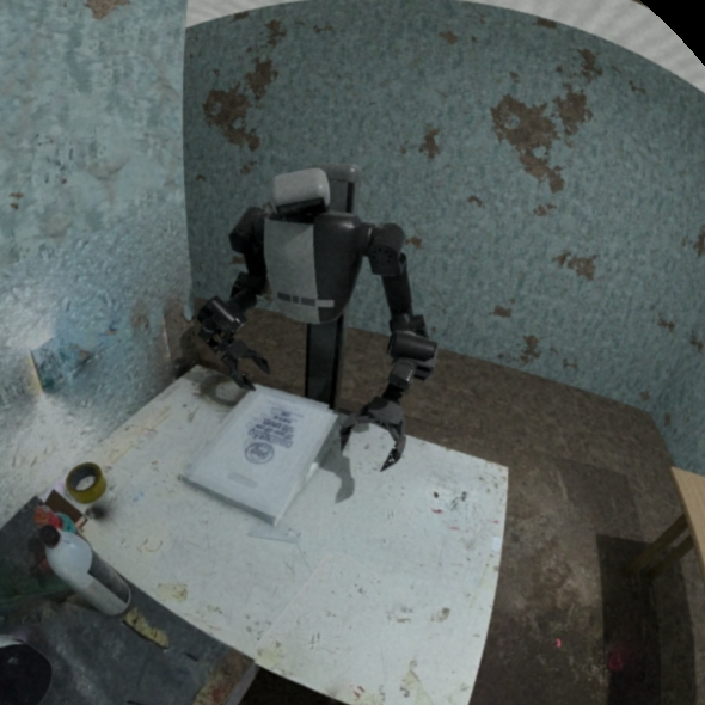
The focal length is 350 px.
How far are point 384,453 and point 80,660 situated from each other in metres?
0.962

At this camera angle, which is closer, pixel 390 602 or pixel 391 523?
pixel 390 602

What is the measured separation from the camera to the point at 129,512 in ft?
2.276

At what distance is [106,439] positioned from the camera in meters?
0.886

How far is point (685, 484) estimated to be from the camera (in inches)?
37.15

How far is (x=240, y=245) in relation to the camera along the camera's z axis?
3.446ft

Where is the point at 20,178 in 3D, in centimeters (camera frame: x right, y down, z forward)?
(-70.5, -41.8, 44.9)

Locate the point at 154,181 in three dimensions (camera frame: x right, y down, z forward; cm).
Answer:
(-58.2, -54.4, 85.8)

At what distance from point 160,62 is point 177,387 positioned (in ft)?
3.708

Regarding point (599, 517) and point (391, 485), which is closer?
point (391, 485)

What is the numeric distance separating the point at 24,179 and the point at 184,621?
1.020m

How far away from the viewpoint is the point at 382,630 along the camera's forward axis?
55.4cm

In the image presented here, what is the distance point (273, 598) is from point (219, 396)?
732 mm

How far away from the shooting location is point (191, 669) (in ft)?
1.299

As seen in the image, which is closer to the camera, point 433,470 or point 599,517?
point 433,470

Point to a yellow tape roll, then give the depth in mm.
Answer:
(71,483), 676 mm

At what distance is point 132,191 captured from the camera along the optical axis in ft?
2.591

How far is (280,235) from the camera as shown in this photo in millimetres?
958

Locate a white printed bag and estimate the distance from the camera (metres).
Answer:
[204,454], 0.862 metres
